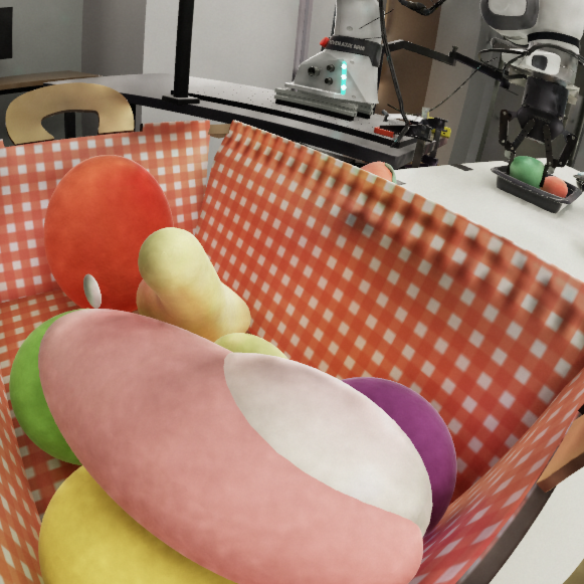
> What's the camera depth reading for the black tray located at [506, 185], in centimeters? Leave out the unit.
63
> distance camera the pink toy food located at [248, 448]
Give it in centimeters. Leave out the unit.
6
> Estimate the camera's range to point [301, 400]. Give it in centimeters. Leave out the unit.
7
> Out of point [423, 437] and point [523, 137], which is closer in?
point [423, 437]
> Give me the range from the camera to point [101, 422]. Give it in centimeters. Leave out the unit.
7
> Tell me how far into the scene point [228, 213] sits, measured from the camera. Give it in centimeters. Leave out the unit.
24
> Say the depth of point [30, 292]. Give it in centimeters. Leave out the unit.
20
